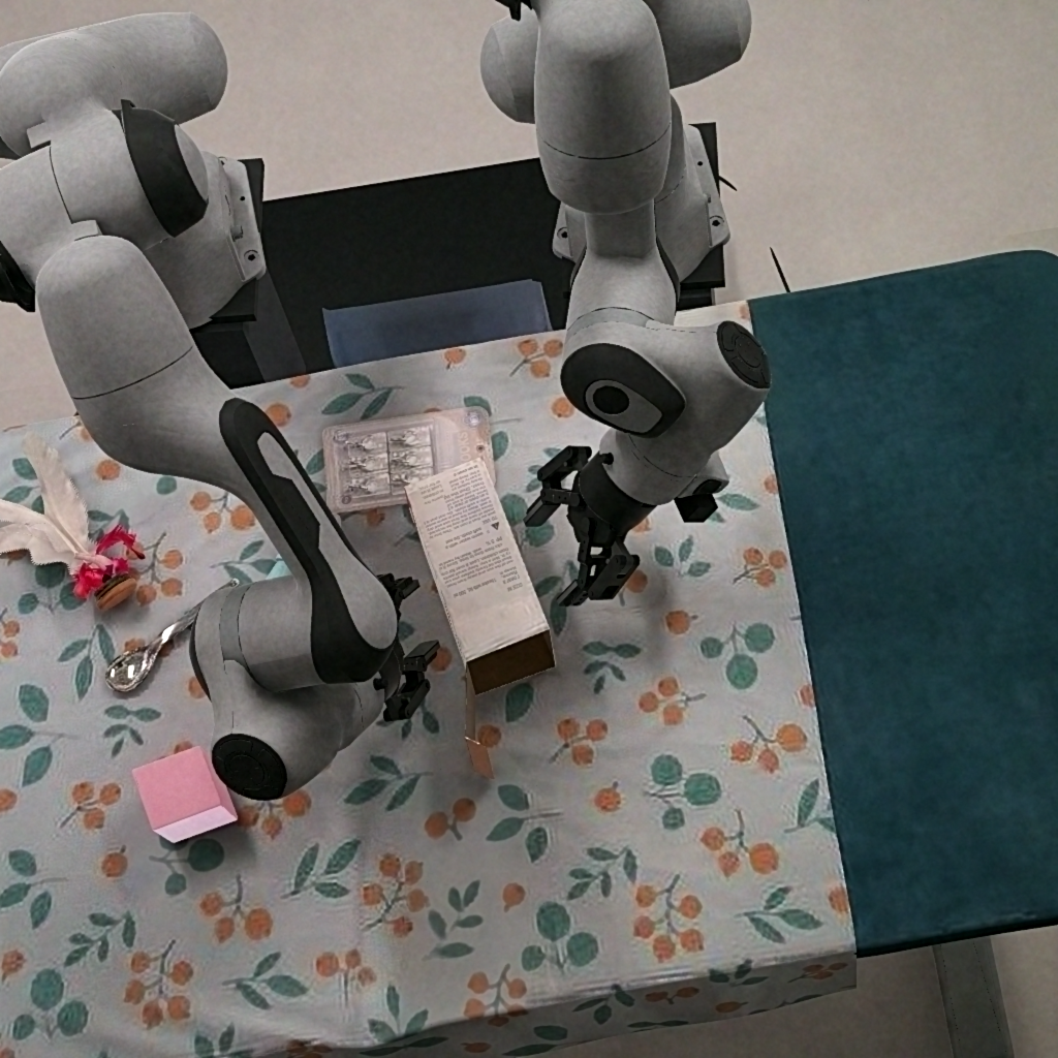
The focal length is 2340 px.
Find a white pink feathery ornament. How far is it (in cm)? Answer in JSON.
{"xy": [63, 509], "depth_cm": 234.5}
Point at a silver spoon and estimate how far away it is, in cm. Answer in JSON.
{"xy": [121, 681], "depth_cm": 232.2}
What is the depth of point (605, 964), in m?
2.139
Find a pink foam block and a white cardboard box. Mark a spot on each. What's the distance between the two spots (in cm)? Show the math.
Pink foam block: at (189, 801), depth ≈ 218.9 cm
White cardboard box: at (496, 618), depth ≈ 220.4 cm
Difference across the image ≈ 33.4 cm
Depth difference = 220.4 - 218.9 = 1.5 cm
Straight-line distance = √(difference across the image² + depth difference²) = √(33.4² + 1.5²) = 33.4 cm
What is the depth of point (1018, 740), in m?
2.190
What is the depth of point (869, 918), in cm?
213.0
